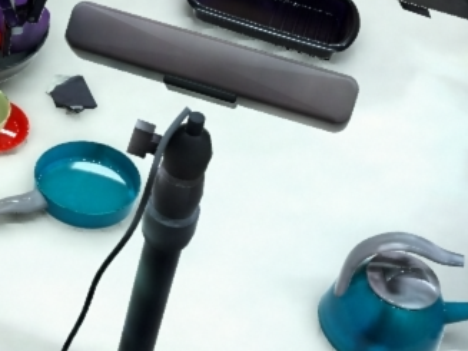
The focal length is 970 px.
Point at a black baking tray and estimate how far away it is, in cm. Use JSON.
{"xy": [258, 10], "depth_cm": 138.0}
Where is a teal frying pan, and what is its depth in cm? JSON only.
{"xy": [108, 181], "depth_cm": 106.1}
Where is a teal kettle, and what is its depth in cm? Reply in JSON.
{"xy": [347, 308], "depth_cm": 93.0}
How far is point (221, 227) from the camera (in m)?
1.048
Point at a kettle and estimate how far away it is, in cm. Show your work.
Location: (405, 285)
Edge pixels: (369, 263), (437, 297)
Size in pixels = sqrt((437 - 369)**2 + (297 - 263)**2) = 76 px
Actual size ~ 7.0 cm
Depth = focal length * actual size / size in pixels = 970 * 7.0 / 76 = 89.3 cm
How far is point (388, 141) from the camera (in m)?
1.214
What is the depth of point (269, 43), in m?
1.328
